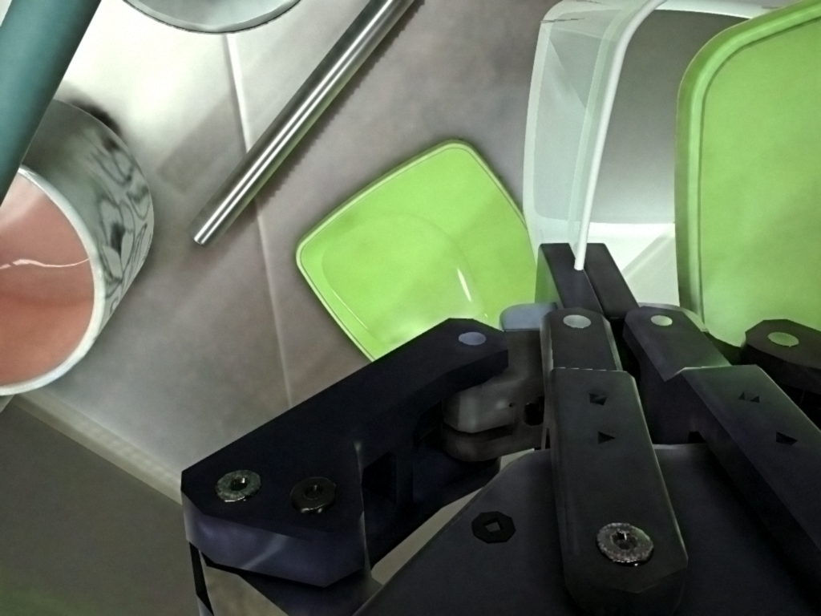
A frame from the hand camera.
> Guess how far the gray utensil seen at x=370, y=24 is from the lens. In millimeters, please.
I'd estimate 304 mm.
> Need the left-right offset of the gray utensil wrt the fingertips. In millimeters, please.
57 mm left to line up with the gray utensil.
